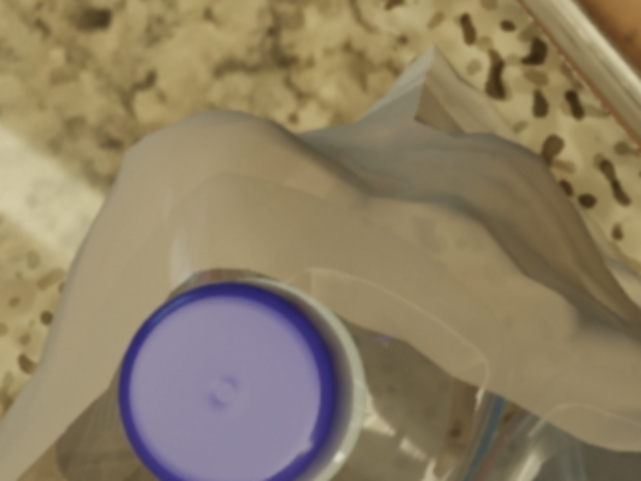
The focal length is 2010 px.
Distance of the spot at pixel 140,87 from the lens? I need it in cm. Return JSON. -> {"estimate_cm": 45.3}
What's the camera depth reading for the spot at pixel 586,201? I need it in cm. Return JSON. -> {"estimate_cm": 44.0}
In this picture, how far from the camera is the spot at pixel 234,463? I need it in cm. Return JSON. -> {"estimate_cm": 26.3}
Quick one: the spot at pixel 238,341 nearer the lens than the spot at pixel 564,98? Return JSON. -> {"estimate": true}
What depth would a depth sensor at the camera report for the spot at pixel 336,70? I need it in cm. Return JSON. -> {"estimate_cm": 44.8}
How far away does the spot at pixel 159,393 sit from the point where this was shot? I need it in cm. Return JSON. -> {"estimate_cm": 26.5}
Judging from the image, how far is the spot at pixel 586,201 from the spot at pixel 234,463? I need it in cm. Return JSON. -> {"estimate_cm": 19.4}
